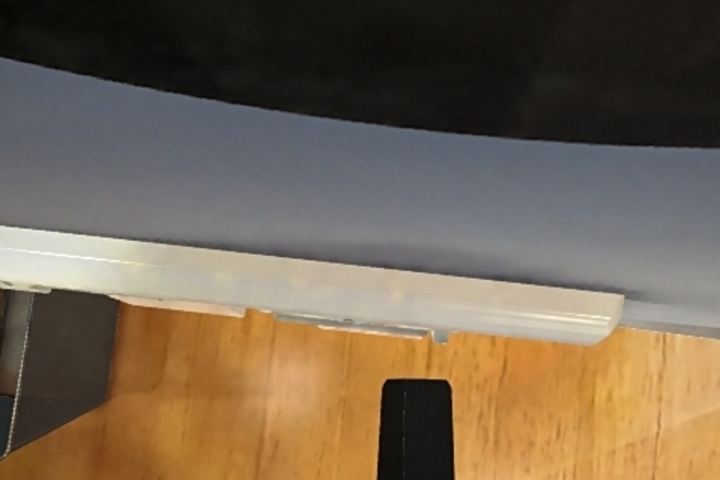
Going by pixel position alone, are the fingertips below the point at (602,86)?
yes

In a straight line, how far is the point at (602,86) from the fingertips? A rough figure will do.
~24 centimeters

